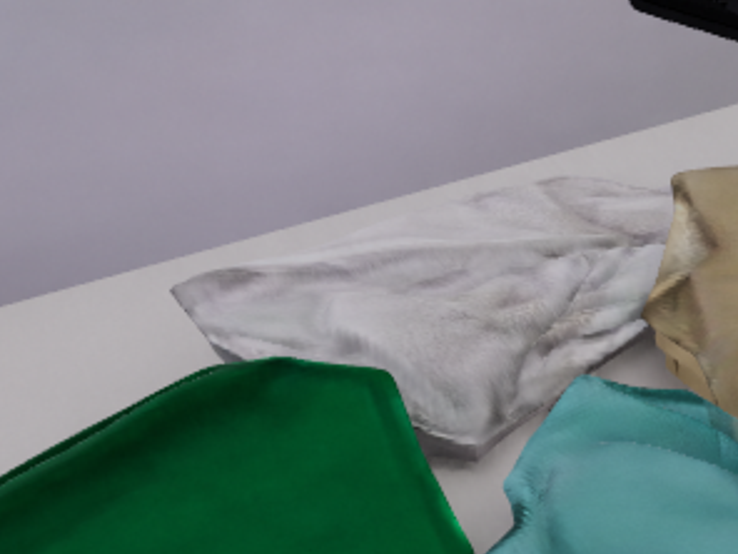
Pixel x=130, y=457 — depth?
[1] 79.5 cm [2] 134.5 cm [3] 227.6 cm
1
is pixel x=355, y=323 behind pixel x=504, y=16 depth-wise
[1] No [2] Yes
1
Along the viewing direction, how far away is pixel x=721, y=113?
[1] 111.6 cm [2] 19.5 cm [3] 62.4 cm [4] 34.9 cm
1
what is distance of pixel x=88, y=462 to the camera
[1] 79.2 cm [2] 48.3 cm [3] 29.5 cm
1
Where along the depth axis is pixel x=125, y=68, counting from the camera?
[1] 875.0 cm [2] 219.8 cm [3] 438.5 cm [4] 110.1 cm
4
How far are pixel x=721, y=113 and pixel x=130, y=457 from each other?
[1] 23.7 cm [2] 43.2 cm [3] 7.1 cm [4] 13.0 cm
2
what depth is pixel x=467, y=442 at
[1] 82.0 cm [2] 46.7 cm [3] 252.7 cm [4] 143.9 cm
1
